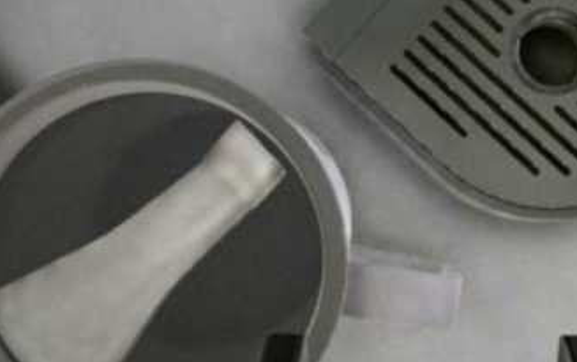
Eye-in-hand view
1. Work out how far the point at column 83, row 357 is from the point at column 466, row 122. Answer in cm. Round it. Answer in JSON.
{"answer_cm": 13}
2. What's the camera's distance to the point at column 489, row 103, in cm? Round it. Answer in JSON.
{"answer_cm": 27}
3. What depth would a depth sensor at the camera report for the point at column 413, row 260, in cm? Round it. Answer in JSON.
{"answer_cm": 26}
